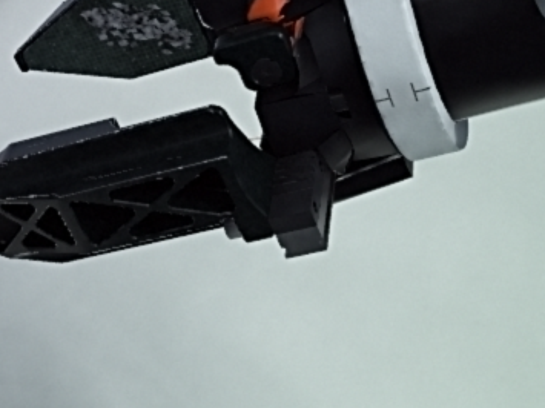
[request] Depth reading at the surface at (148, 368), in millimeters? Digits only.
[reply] 526
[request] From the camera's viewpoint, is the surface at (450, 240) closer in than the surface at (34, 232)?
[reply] no
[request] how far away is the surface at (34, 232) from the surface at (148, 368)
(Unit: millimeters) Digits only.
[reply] 264
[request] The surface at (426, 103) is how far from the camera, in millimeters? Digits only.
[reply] 249
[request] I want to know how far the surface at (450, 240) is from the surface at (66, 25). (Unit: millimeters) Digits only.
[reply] 335
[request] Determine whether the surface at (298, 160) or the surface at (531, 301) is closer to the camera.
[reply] surface at (298, 160)
